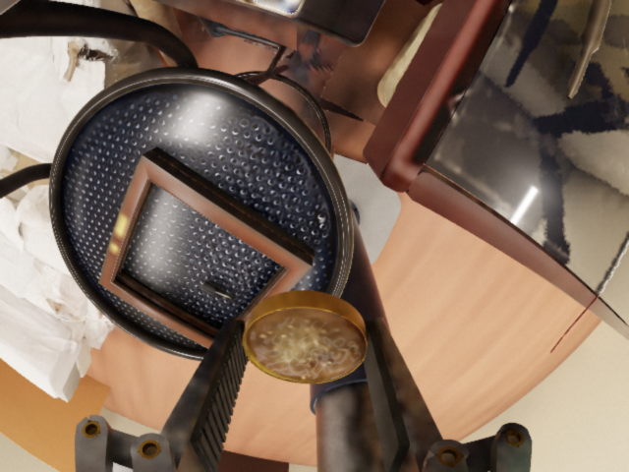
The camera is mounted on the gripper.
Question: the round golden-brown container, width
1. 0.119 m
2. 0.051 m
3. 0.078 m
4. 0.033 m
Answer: 2. 0.051 m

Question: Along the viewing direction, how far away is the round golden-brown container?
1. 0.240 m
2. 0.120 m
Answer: 2. 0.120 m

